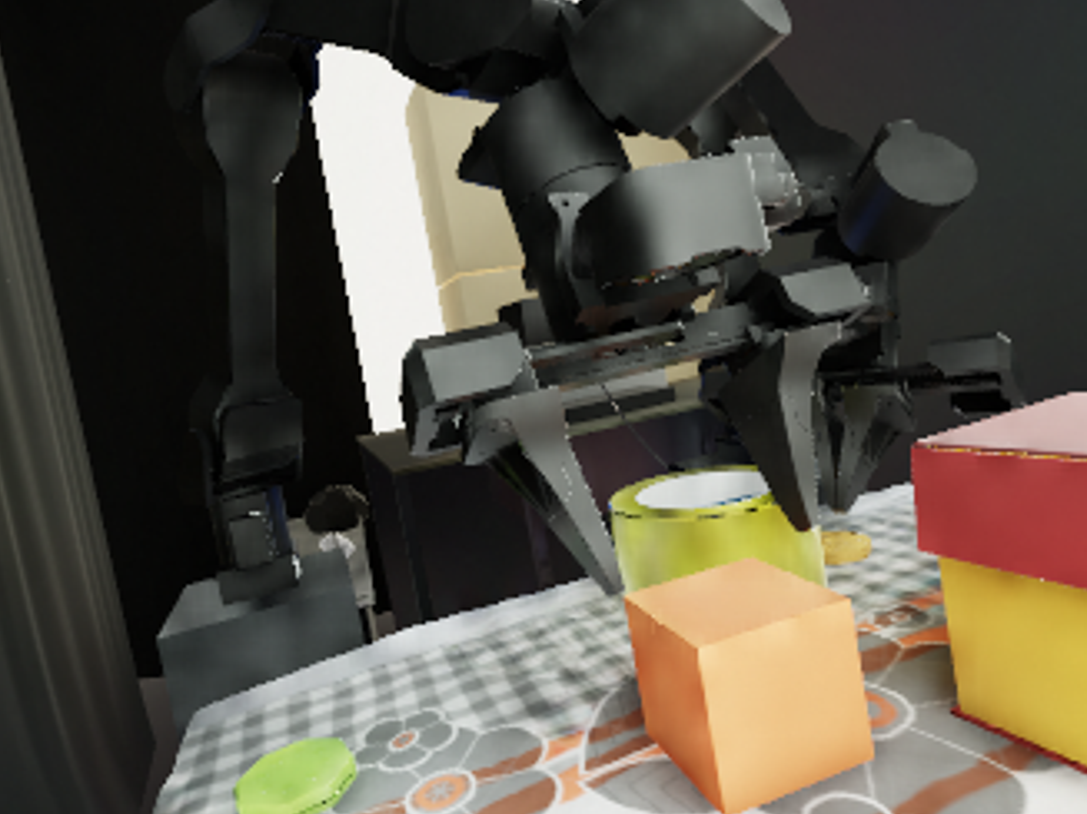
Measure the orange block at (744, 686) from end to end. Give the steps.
Actual size ≈ 8.0 cm
Opposite edges: (642, 704), (860, 666)
Size in pixels = √((860 − 642)² + (704 − 666)²) = 221 px
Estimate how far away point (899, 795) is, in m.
0.221
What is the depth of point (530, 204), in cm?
28.4
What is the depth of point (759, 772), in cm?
22.5
